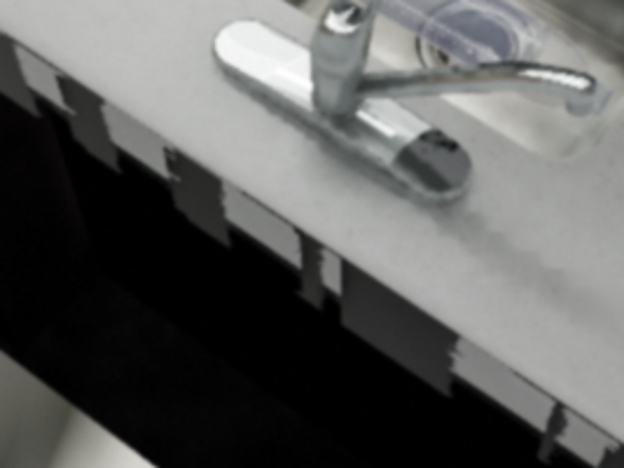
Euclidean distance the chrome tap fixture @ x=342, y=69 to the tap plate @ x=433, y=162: 11 centimetres
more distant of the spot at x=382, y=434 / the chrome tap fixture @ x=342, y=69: the spot at x=382, y=434
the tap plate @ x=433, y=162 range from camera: 115 centimetres
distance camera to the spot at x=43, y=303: 200 centimetres
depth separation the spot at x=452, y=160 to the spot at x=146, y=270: 79 centimetres
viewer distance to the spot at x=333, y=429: 194 centimetres
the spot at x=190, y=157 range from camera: 109 centimetres
